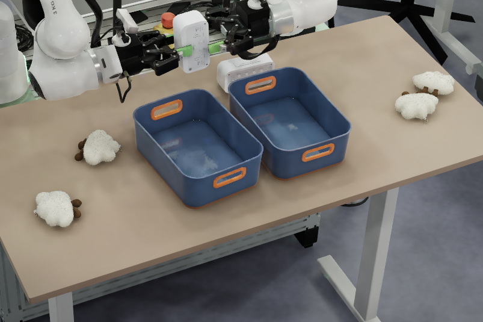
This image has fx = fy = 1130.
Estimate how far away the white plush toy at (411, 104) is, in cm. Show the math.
True size ≈ 9.7 cm
Edges: (395, 100), (434, 110)
Apparent size = √((434 − 395)² + (110 − 100)²) = 40 px
Distance = focal length × true size ÷ apparent size = 1130 × 9.7 ÷ 40 = 274.0 cm
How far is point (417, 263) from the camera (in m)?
3.606
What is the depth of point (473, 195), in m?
3.889
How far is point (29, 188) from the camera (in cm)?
243.5
